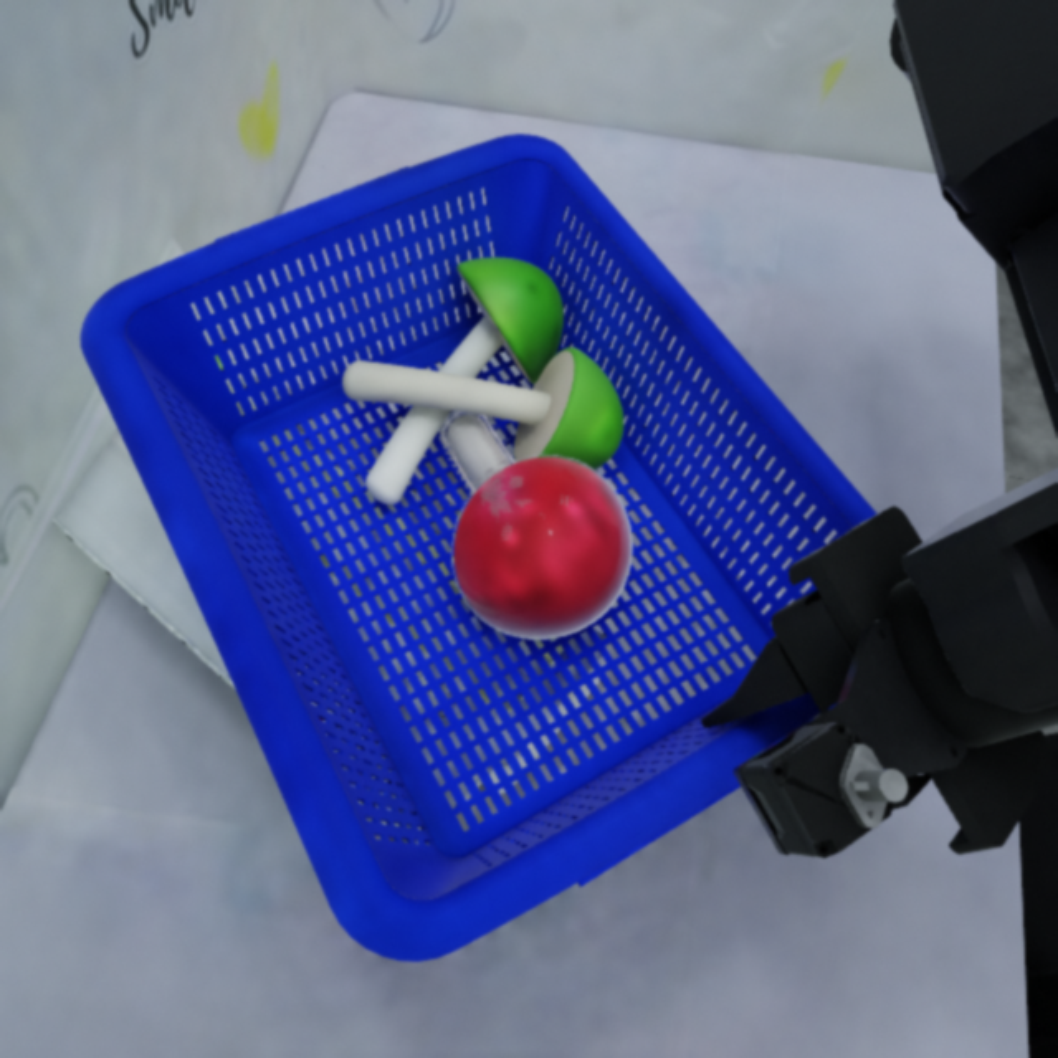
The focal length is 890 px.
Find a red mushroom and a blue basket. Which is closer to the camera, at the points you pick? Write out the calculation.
Red mushroom: at (534, 513), depth ≈ 40.1 cm
Blue basket: at (463, 878), depth ≈ 32.9 cm
Depths: 32.9 < 40.1
Closer: blue basket
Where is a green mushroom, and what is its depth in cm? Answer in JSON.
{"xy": [534, 338], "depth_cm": 47.8}
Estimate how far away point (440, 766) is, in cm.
42.3
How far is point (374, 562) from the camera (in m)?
0.545
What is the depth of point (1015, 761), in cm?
29.1
